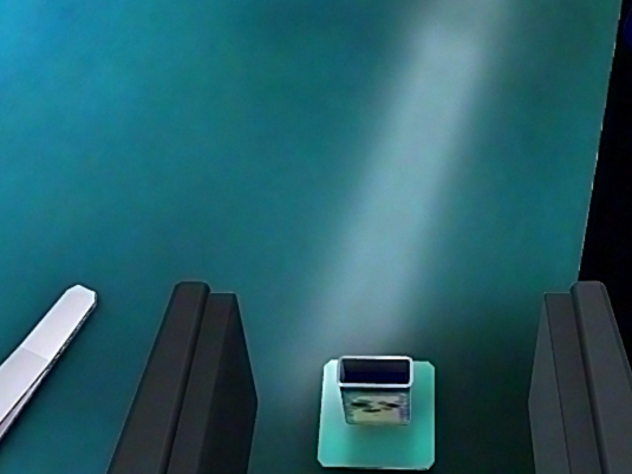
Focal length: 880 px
From where the picture was taken, the spot at pixel <336, 359> is about 18 cm away.
From the lens, the spot at pixel <392, 141> is about 21 cm away.
The depth of the spot at pixel <476, 322> is 19 cm.
In this image, the depth of the spot at pixel <102, 374> is roughly 19 cm.
When the spot at pixel <493, 453> and the spot at pixel <208, 181> are compared by camera distance, the farther is the spot at pixel <208, 181>.
The distance from the camera to the spot at pixel <514, 209> is 20 cm.
